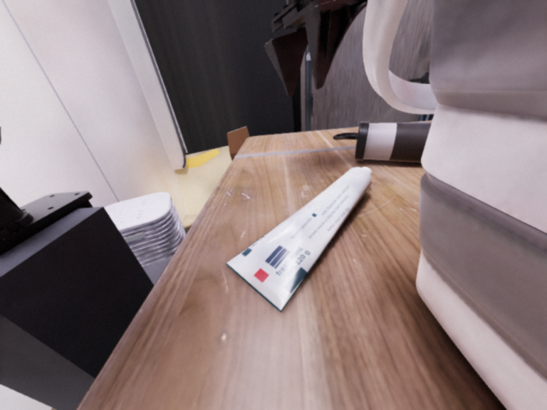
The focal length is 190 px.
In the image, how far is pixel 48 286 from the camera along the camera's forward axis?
20.7 cm

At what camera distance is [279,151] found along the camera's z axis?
430 millimetres

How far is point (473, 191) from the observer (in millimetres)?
63

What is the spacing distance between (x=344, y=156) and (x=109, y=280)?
43.5 centimetres

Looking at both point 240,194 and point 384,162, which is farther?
point 384,162

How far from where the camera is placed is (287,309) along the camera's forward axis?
0.12 meters

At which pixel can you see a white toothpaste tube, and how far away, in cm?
[274, 258], 15.1 cm

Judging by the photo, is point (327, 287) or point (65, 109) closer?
point (327, 287)

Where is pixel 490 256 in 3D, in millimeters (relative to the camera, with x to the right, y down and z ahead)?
(73, 17, 65)

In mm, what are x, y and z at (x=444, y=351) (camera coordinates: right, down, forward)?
(86, 74, 96)

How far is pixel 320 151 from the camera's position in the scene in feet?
1.34

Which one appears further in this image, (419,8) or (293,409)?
(419,8)

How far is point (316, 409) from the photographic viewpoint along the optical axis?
8.3cm

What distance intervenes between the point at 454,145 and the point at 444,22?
0.127 feet

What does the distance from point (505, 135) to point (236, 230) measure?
18.3 cm

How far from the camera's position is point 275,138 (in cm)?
55.4

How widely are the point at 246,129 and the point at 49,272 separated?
1395 mm

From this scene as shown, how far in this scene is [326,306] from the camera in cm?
12.2
